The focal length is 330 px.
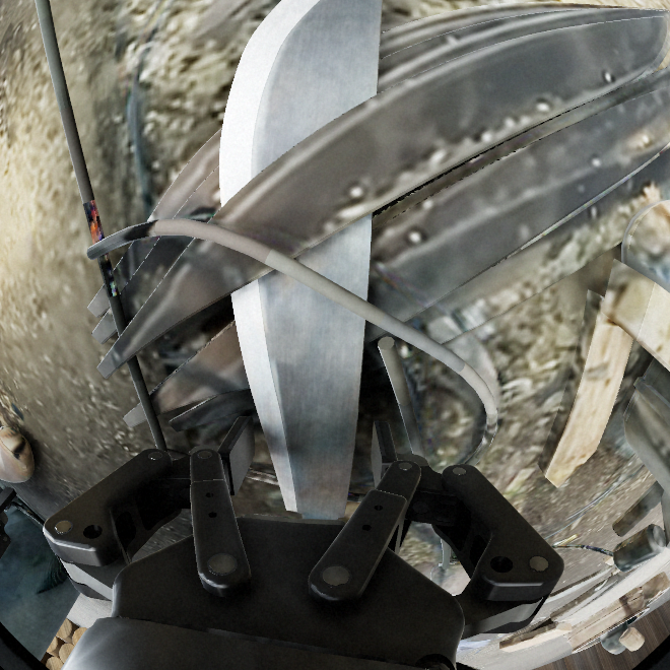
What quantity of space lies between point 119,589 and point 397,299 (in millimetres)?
131

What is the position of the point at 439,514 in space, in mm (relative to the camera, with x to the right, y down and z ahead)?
(36, 63, 102)

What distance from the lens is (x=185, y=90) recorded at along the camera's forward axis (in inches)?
4.11

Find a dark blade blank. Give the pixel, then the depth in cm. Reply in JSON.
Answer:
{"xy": [503, 204], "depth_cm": 11.4}

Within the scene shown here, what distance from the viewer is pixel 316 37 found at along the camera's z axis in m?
0.09

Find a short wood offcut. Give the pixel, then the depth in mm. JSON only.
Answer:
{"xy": [623, 304], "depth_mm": 101}

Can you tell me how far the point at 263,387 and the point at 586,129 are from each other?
0.19m

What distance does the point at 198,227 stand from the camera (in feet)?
0.31

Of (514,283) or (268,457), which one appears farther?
(268,457)

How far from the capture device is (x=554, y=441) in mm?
168

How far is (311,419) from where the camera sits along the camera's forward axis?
0.15 m

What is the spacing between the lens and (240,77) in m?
0.10

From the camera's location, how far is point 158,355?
0.512ft

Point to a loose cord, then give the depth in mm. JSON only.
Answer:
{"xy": [120, 237], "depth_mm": 98}

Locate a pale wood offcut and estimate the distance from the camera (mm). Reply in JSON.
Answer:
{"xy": [593, 372], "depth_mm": 141}

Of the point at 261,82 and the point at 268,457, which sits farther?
the point at 268,457

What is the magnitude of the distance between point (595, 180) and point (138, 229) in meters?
0.18

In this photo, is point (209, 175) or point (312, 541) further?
point (209, 175)

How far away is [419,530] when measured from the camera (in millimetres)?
216

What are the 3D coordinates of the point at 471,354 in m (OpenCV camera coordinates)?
(0.066, 0.010, 0.152)

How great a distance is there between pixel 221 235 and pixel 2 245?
0.584ft
